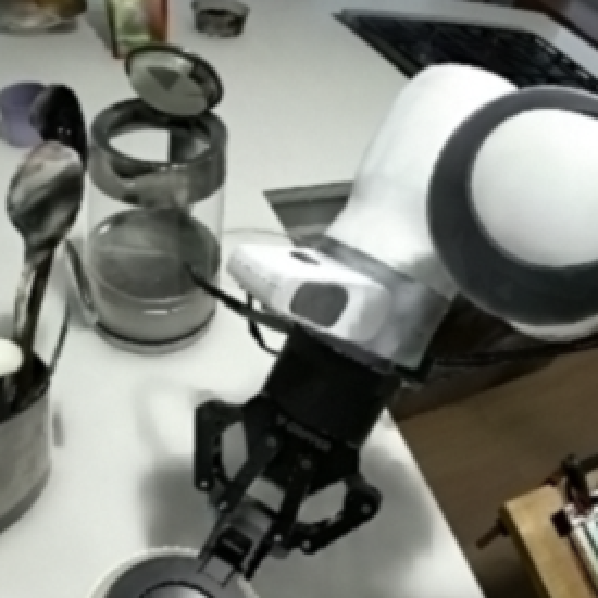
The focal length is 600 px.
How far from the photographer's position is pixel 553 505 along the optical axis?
0.828 meters

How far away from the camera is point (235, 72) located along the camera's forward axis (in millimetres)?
1129

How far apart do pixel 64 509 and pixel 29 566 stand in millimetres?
64

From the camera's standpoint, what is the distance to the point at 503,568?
1.500 meters

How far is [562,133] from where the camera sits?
8.03 inches

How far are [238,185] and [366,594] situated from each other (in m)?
0.591

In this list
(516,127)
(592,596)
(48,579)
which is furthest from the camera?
(592,596)

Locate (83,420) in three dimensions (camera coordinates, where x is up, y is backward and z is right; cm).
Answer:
(-12.2, -56.1, -21.3)

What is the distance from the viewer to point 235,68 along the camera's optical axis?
45.02 inches

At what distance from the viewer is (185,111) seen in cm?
52.8

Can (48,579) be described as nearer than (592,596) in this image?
Yes

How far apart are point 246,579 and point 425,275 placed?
231 mm

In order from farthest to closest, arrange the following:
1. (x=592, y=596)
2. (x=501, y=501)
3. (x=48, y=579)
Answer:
(x=501, y=501) → (x=592, y=596) → (x=48, y=579)

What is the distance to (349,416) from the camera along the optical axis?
341 millimetres

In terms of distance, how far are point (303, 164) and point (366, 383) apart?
66.3 centimetres

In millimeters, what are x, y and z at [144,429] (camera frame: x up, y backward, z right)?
(-130, -572, -152)

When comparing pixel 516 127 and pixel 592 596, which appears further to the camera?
pixel 592 596

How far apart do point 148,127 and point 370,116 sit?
24.77 inches

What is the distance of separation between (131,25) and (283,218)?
1.686 feet

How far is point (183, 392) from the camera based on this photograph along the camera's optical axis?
0.612 m

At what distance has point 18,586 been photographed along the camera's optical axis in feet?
1.426

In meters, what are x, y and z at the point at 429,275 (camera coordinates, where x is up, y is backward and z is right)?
(0.013, -0.323, 0.071)

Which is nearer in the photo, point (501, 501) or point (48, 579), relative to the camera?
point (48, 579)
